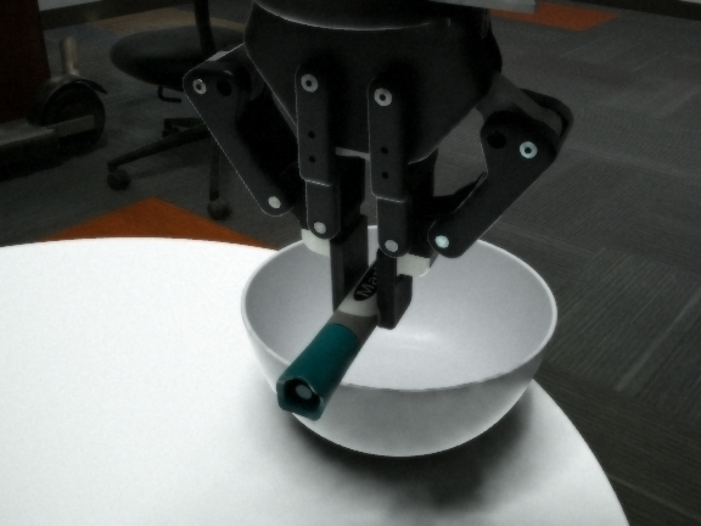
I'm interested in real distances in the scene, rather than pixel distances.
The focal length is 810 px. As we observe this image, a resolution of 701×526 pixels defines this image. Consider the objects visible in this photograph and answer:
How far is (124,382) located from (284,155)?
0.238 meters

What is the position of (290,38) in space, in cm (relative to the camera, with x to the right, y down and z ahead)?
(-1.9, -7.0, 25.6)

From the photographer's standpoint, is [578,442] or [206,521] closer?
[206,521]

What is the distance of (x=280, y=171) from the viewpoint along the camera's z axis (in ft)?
1.020

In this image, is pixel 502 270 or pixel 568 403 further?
pixel 568 403

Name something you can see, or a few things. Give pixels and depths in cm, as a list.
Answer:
- teal marker (307, 376): 26.9 cm

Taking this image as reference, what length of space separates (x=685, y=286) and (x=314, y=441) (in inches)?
71.23

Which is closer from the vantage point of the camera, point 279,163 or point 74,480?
point 279,163

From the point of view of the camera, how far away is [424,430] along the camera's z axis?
0.387 meters

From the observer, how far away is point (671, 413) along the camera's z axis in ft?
5.236

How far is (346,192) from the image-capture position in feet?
0.985

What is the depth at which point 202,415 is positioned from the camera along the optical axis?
46.3 centimetres

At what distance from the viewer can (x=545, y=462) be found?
1.411ft

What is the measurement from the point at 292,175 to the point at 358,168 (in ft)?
0.079

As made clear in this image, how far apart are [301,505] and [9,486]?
0.483 ft

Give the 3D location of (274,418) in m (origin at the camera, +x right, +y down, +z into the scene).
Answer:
(-0.043, 0.088, 0.461)

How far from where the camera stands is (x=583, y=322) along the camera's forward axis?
1885 millimetres

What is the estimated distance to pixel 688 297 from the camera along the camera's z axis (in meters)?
1.984
